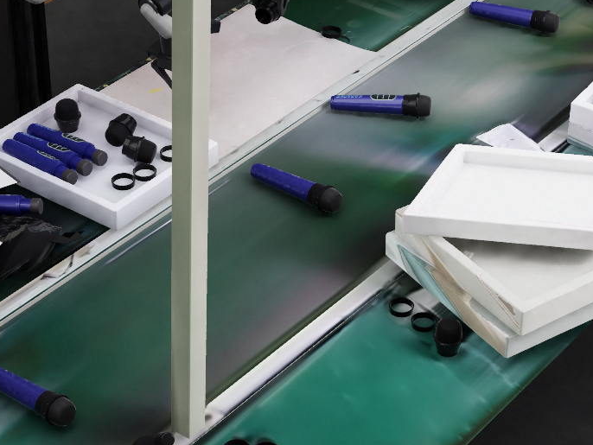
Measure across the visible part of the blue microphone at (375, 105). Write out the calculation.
Physical span ≈ 20.4 cm
Opposite edges: (330, 105), (431, 105)
Span in pixels = 431 - 330 = 101 px
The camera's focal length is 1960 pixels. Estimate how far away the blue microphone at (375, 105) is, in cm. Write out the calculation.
Depth = focal length * physical span / span in pixels = 1960 * 20.4 / 101 = 395.9 cm
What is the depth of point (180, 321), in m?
2.968
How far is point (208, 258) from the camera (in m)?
3.482
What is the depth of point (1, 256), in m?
3.349
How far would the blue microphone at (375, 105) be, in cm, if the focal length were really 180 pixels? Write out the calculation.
Depth = focal length * physical span / span in pixels = 180 * 20.4 / 101 = 36.4 cm
